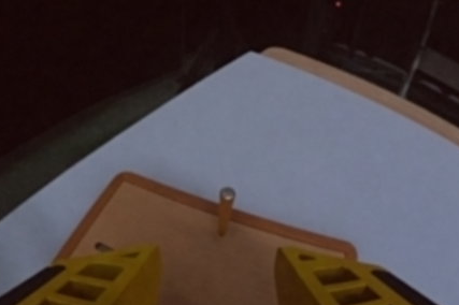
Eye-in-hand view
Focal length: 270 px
In the gripper's own frame, what is the left/right and up/down move toward the point at [227, 73]? Use a full sentence. For the TCP to aim directly at the point at [227, 73], the required in-plane correction is 10 mm to the right and 32 mm up.
How far ahead of the fingertips is the point at [357, 133], measured along the gripper's pointing direction? Use a full sentence. The axial distance from the jaws to the point at [357, 133] is 175 mm.
Is the point at [227, 73] beyond where the jaws end up after a 190 mm advance along their pointing direction? Yes or no? yes
How much lateral travel brings the tool tip in line with the point at [357, 133]? Use a full sentence. The side offset from the fingertips to the point at [357, 133] works out to 145 mm to the right.
